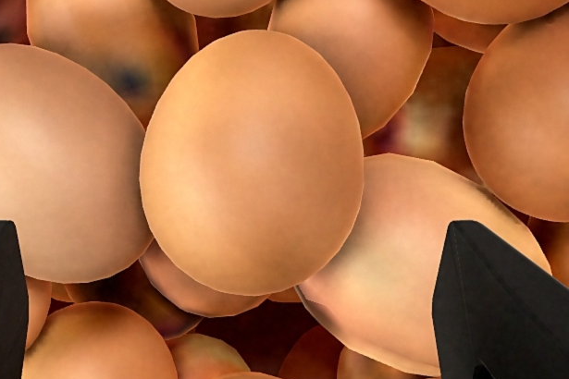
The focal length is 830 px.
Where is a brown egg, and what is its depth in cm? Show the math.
Position in the image: (279, 182)
Opposite edges: (251, 29), (251, 295)
Size in pixels = 295 − 29 = 266 px
Physical size ≈ 4.6 cm
Depth = focal length × physical size / size in pixels = 830 × 4.6 / 266 = 14.4 cm
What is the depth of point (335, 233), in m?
0.140
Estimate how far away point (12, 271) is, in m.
0.087
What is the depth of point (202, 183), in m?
0.134
